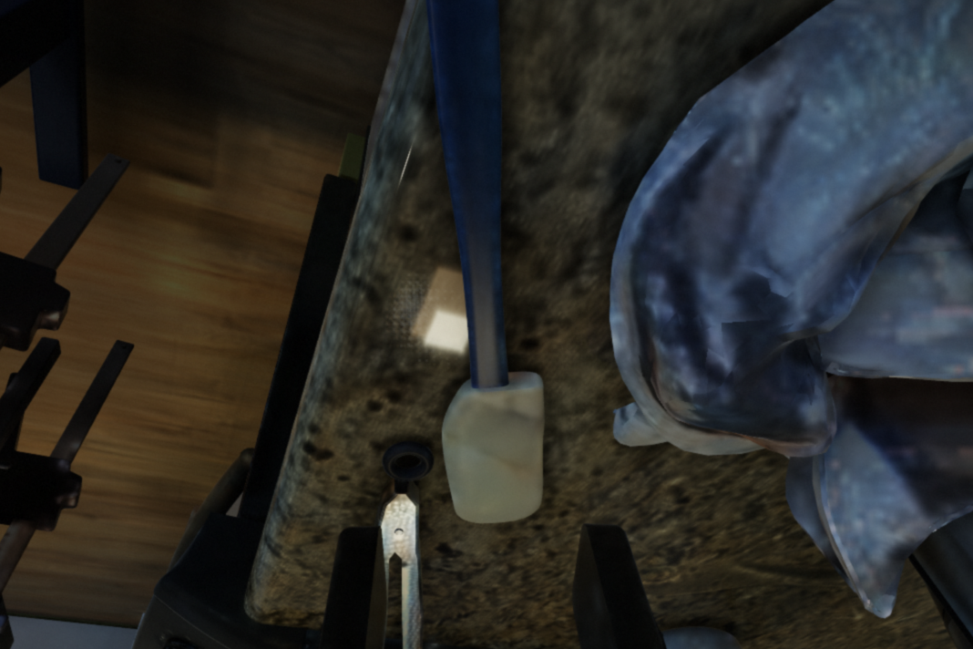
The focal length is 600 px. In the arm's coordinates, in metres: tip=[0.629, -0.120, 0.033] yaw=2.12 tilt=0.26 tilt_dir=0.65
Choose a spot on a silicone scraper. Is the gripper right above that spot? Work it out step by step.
Silicone scraper: pixel (506, 473)
Where the gripper would land: (456, 231)
Error right in the image ≈ 0.023 m
Error up in the image ≈ -0.120 m
Image right, in the arm's axes = (cos(yaw), sin(yaw)) = (cos(2.12), sin(2.12)) = (-0.522, 0.853)
Image up, in the arm's axes = (-sin(yaw), cos(yaw)) = (-0.853, -0.522)
Move = error right × image right + error up × image up = 0.023 × (-0.522, 0.853) + (-0.120) × (-0.853, -0.522) = (0.090, 0.082) m
Target = tip + move = (0.629, -0.120) + (0.090, 0.082) = (0.719, -0.038) m
Length of the move = √(0.090² + 0.082²) = 0.122 m
Lined up (within 0.02 m)? 0.122 ≥ 0.02, so no
